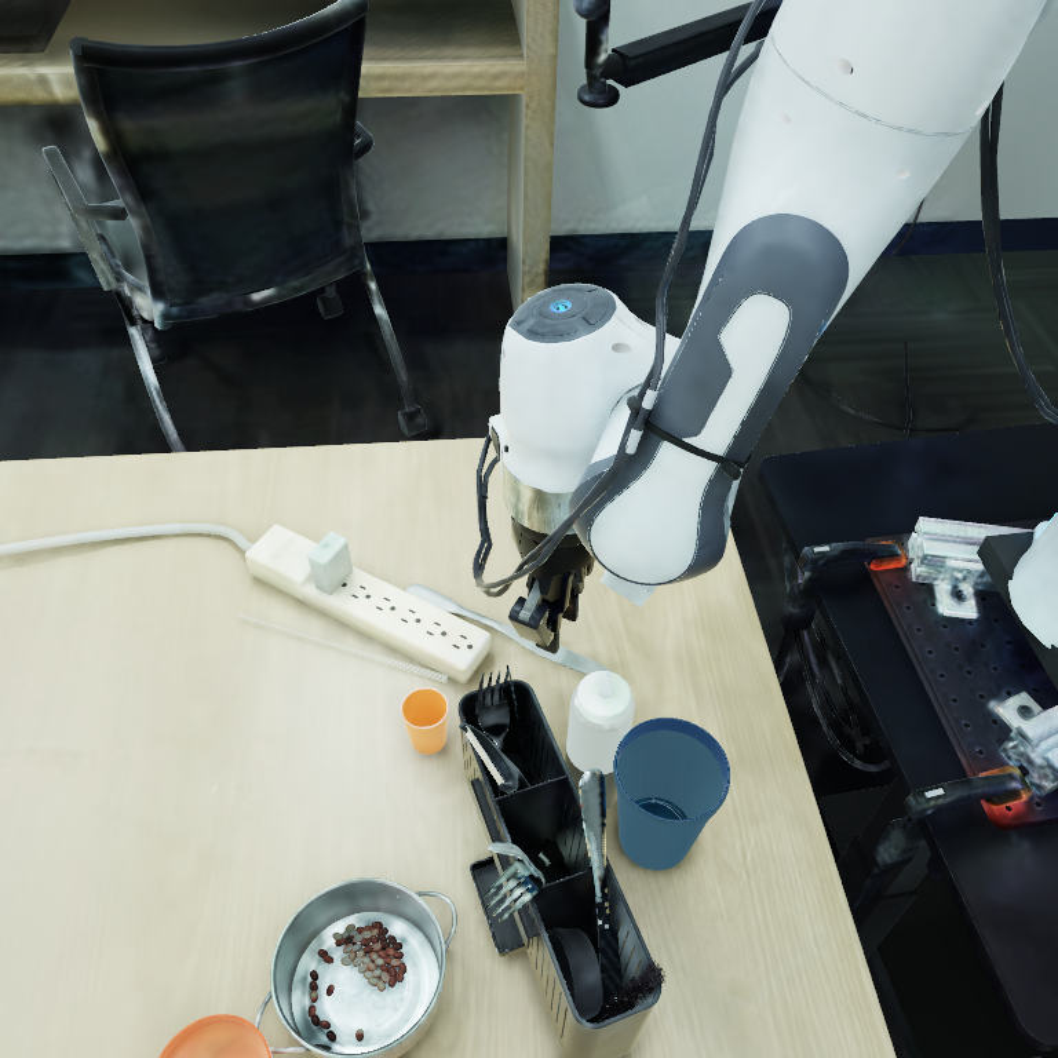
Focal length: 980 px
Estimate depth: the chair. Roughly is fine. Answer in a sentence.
Its depth is about 146 cm.
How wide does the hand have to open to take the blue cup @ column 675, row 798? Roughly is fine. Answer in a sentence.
I'd say 8 cm.
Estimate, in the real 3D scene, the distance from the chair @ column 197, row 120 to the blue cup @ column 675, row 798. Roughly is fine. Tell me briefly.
~122 cm
